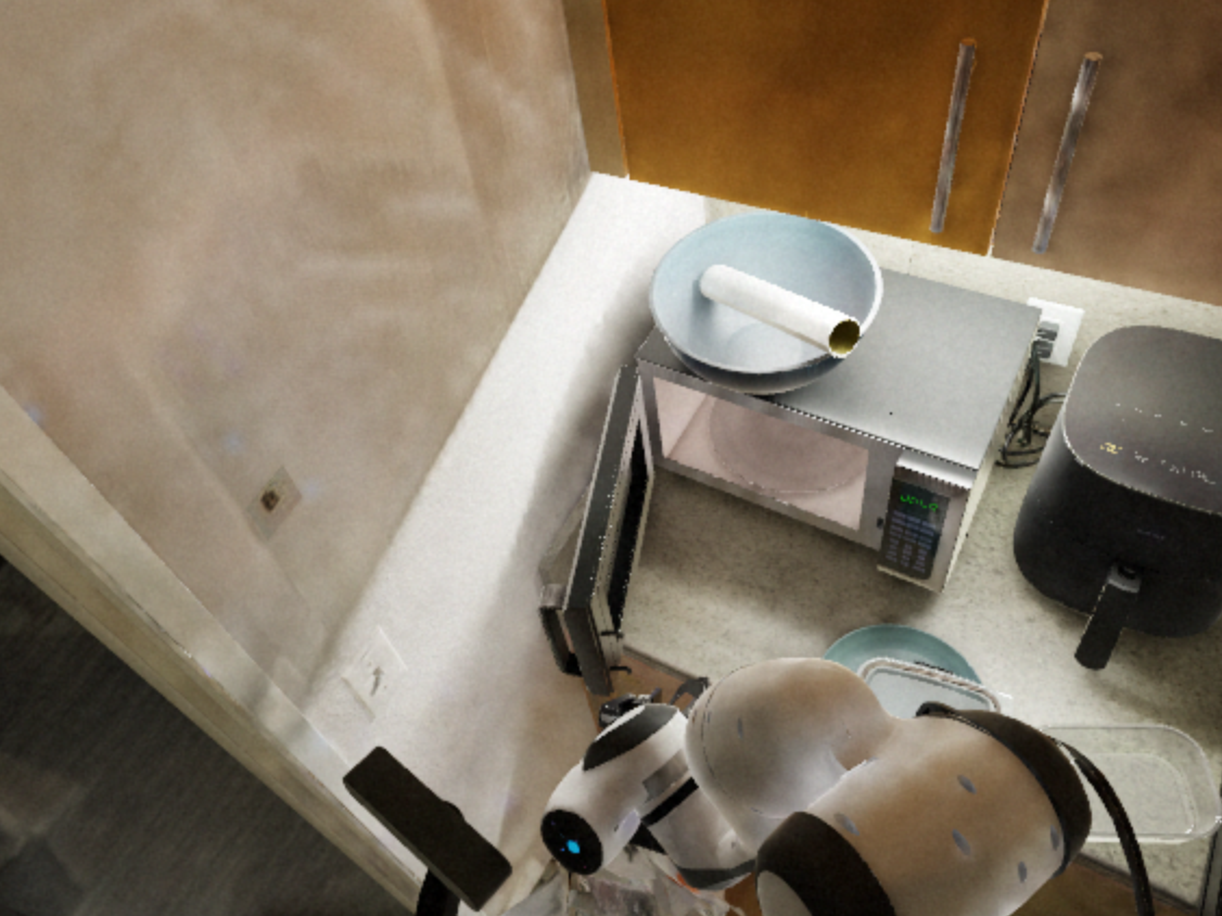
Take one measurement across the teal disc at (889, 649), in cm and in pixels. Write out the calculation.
True size ≈ 17.0 cm
Endpoints: (831, 644), (963, 656)
Size in the image = √((963 − 831)² + (656 − 644)²) = 133 px
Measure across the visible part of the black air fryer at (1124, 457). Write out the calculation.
True size ≈ 37.7 cm
Endpoints: (1124, 328), (1124, 629)
Size in the image = 629 − 328 = 301 px
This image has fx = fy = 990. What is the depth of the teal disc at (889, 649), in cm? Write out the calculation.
Depth = focal length × true size ÷ size in the image = 990 × 17.0 ÷ 133 = 126.5 cm
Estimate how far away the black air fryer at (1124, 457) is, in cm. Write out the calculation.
Depth = focal length × true size ÷ size in the image = 990 × 37.7 ÷ 301 = 124.0 cm
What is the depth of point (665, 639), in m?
1.440
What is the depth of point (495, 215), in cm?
105.0
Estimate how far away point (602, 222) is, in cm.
127.1
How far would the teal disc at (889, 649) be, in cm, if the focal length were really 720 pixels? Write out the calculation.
Depth = focal length × true size ÷ size in the image = 720 × 17.0 ÷ 133 = 92.0 cm
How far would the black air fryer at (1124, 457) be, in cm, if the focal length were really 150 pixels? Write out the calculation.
Depth = focal length × true size ÷ size in the image = 150 × 37.7 ÷ 301 = 18.8 cm
